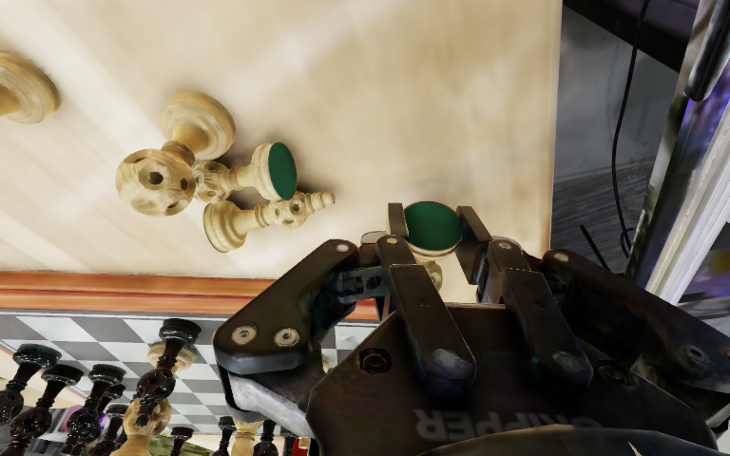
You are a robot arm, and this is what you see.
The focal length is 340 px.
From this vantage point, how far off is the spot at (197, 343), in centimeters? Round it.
Around 28 cm
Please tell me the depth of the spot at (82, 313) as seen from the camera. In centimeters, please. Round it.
Around 25 cm
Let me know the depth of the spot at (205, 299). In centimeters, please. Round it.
Around 24 cm
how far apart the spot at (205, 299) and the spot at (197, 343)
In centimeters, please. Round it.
Around 7 cm
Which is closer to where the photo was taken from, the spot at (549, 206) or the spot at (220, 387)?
The spot at (549, 206)
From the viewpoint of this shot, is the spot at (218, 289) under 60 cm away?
Yes
